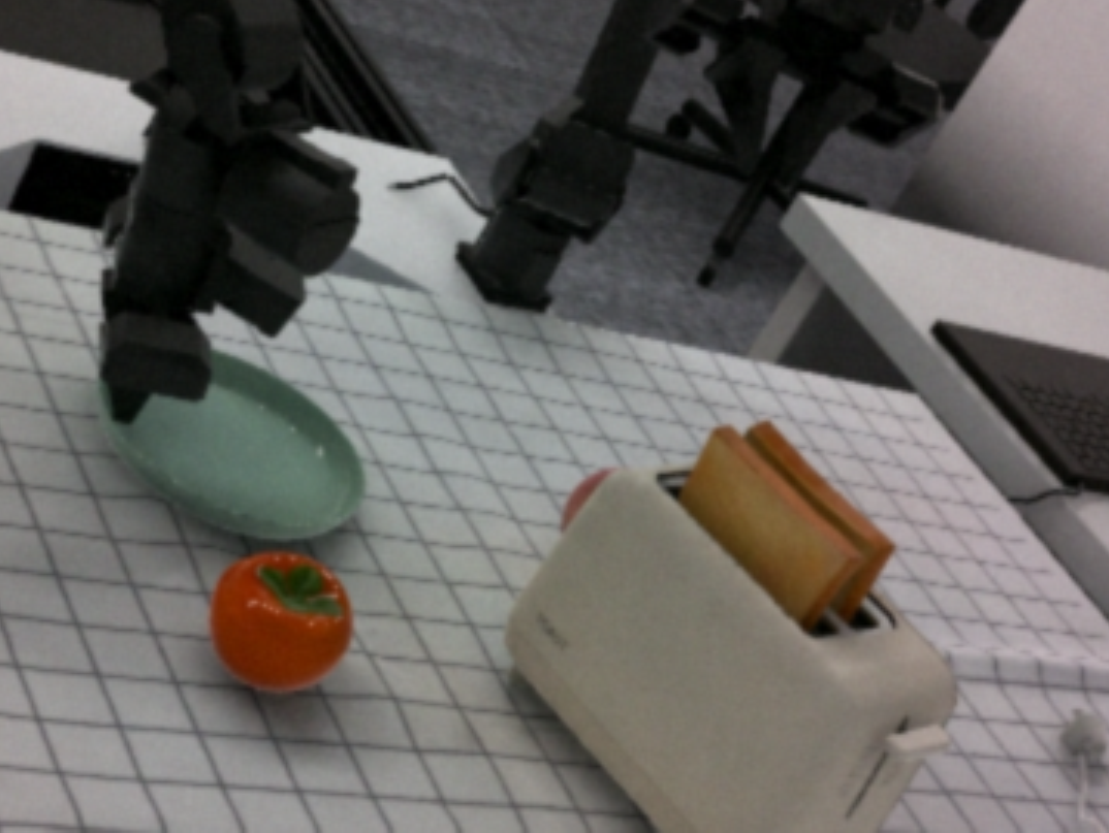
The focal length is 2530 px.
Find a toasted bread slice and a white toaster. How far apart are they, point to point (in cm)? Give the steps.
Toasted bread slice: pixel (748, 487), depth ≈ 142.0 cm
White toaster: pixel (865, 692), depth ≈ 136.7 cm
Difference in the image plane ≈ 12.2 cm
Depth difference = 142.0 − 136.7 = 5.3 cm
Distance = √(difference in the image plane² + depth difference²) = √(12.2² + 5.3²) = 13.3 cm
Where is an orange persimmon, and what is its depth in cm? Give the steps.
Location: (280, 614)
Opposite edges: (207, 622), (353, 622)
Span in pixels = 353 − 207 = 146 px
Real span ≈ 8.0 cm
Depth = focal length × real span / span in pixels = 2530 × 8.0 / 146 = 138.6 cm
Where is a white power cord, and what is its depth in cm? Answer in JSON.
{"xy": [1082, 735], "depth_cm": 177.1}
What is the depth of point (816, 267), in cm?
237.0
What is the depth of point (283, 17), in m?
1.43
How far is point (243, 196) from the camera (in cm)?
141.9
